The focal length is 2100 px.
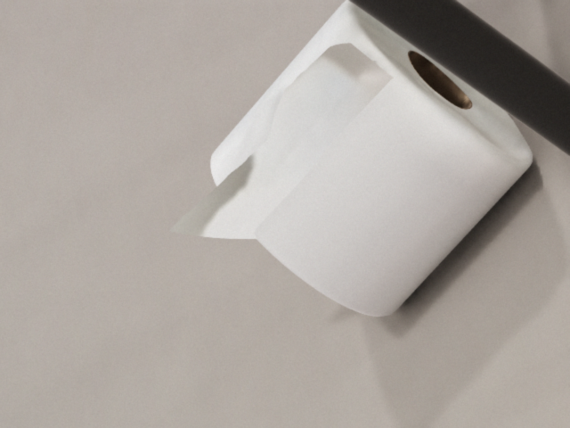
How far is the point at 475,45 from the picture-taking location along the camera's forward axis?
73.7 centimetres

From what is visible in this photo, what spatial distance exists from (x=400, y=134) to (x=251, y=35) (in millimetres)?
373

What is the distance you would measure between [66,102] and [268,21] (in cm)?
23.8

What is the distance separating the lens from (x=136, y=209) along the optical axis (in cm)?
130.2

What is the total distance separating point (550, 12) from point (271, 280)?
0.700ft

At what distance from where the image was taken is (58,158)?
56.53 inches

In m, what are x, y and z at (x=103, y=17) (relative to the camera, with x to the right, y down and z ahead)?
(-0.129, -0.140, 1.495)

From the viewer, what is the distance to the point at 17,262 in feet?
4.607

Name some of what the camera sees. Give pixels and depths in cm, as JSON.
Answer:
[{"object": "toilet paper roll", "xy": [362, 187], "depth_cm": 94.7}]

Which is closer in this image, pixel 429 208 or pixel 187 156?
pixel 429 208

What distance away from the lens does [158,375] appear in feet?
3.863

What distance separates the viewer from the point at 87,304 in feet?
4.236

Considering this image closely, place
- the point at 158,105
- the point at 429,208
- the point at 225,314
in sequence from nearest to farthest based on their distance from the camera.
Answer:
1. the point at 429,208
2. the point at 225,314
3. the point at 158,105

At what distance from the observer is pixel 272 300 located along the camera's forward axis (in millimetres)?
1120

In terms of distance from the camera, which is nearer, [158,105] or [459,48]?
[459,48]

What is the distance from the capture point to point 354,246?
0.958m

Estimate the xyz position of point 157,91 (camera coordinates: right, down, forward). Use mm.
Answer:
(-83, -80, 1364)

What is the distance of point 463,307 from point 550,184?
7.0cm
